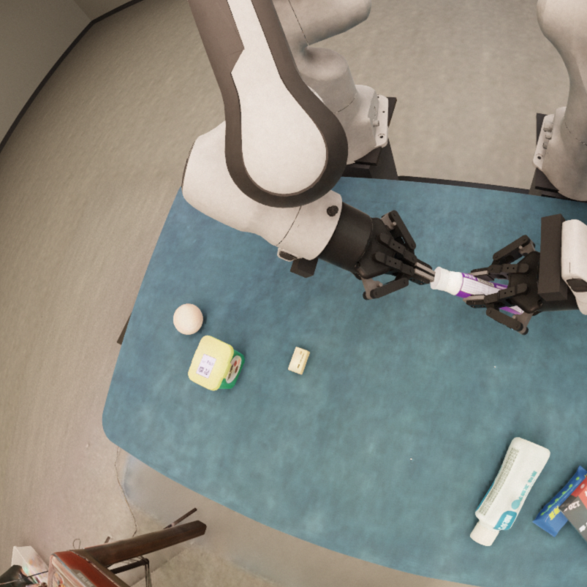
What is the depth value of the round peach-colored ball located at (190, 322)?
73.3 cm.
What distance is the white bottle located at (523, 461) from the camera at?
42.9 cm.
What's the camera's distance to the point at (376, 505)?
54.3 cm.
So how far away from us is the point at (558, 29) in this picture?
32.0 cm.
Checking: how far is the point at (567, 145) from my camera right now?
48.7 cm.
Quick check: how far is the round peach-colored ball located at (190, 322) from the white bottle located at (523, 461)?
63.2 cm.
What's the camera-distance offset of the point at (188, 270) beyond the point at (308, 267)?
34.5 cm.
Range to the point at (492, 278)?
47.6 cm.
